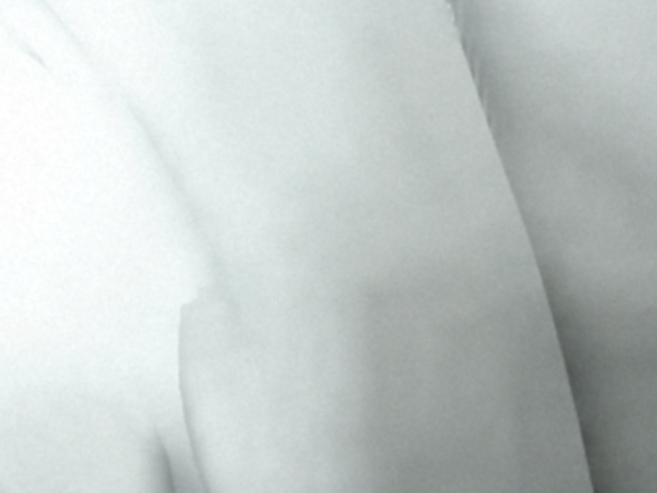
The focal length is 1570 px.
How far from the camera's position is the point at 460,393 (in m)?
0.079

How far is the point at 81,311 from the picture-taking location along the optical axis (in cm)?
8.3

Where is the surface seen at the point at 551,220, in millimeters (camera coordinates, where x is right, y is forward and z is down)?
(14, 100, -2)

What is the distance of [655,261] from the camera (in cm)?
10.3

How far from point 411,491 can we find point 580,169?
0.038 m

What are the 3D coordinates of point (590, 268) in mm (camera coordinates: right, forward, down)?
(16, 99, 1)

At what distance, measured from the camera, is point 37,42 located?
3.78 inches

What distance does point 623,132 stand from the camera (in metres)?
0.108

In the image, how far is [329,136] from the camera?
8.7 cm

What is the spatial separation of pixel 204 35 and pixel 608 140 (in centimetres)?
3.1

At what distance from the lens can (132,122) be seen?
0.299 ft

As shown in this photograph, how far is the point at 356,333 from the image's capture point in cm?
7.7

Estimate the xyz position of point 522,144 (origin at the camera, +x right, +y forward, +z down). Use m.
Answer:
(0.013, 0.104, -0.007)

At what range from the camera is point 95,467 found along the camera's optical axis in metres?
0.077
